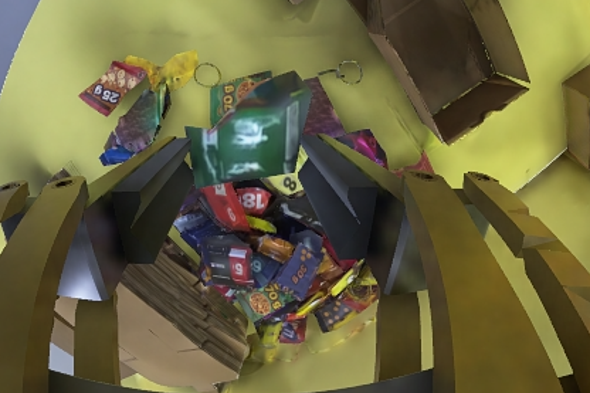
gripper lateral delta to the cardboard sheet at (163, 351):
Left 12.7 cm.
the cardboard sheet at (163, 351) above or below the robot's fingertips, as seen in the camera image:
Below.
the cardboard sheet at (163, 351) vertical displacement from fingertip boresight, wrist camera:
Down 31.1 cm.
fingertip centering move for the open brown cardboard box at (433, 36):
Right 17.3 cm / up 9.5 cm.
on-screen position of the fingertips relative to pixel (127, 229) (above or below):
Above.
